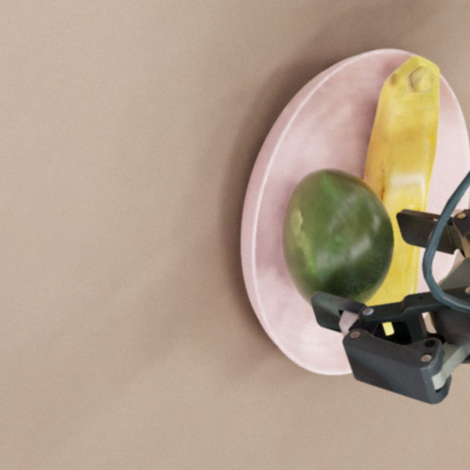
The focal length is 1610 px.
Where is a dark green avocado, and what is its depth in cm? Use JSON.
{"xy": [328, 204], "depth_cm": 89.6}
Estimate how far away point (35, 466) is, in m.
0.850
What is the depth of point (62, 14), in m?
0.790
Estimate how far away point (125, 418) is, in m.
0.891
